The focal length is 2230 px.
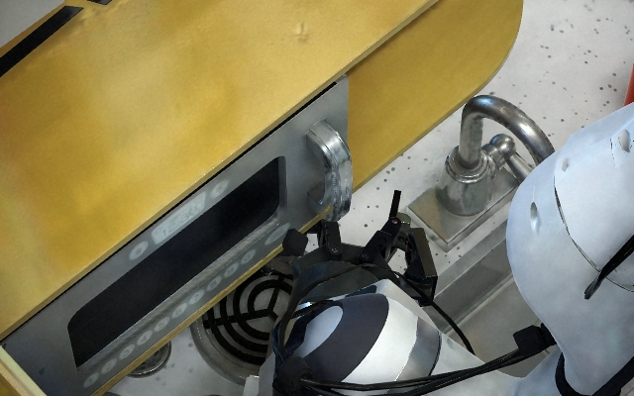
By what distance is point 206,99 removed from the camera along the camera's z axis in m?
1.511

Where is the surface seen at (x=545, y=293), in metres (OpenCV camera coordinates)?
(0.138, 0.058, 1.346)

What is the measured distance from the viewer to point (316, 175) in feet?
5.300

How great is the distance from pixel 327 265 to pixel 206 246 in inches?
4.91

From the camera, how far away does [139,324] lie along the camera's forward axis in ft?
5.206

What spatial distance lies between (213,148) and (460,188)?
0.444 metres

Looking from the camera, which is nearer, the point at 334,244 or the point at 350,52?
the point at 350,52

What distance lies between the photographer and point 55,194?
147.5cm

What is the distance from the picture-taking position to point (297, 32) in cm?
153.8

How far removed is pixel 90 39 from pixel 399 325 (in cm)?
29.0

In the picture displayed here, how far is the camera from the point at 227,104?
1509mm

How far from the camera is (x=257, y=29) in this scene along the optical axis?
153.9 cm

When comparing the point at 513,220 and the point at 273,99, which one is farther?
the point at 273,99

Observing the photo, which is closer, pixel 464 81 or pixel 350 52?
pixel 350 52

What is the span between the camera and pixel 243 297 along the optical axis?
1.901m

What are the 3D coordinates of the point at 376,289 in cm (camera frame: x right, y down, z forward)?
(4.3, 6.6, 160.0)

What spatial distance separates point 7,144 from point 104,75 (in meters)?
0.083

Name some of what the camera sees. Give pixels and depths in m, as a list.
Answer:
- tap lever [499,145]: 1.922 m
- faucet [511,118]: 1.769 m
